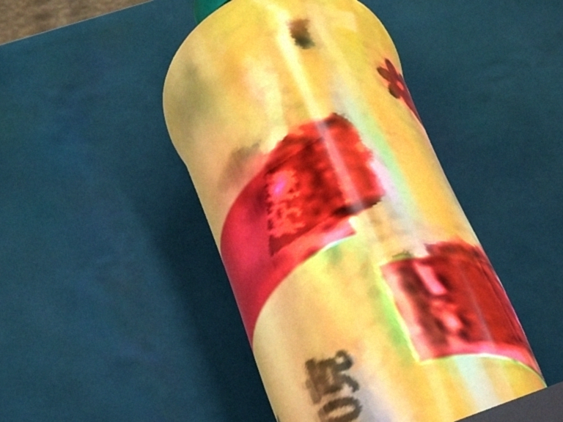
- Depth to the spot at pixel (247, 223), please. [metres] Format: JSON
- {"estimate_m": 0.510}
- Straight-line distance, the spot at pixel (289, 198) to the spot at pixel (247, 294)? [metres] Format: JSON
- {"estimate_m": 0.024}
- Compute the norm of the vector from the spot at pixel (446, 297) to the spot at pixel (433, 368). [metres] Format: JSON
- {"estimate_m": 0.021}
